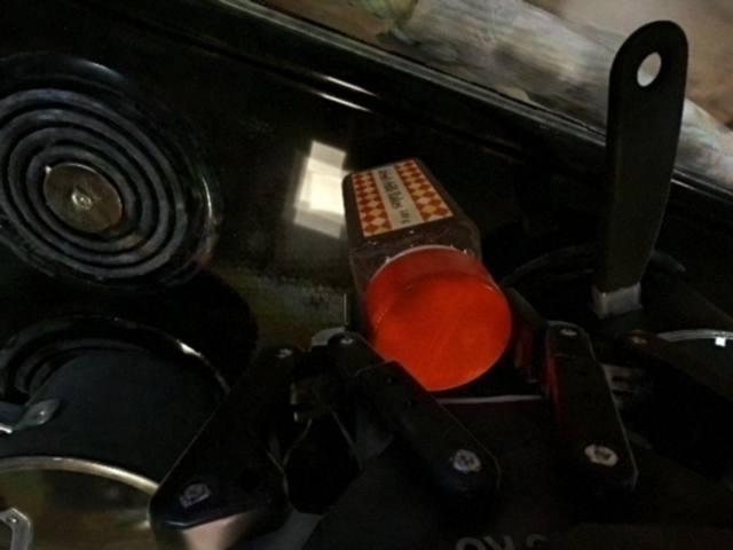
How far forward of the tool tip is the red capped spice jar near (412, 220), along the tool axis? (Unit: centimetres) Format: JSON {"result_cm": 1.6}
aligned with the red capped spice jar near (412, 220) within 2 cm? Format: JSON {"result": false}
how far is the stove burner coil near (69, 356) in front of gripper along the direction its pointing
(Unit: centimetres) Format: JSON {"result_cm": 17.9}
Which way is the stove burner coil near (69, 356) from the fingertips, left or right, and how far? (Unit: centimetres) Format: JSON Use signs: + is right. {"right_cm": -29.7}
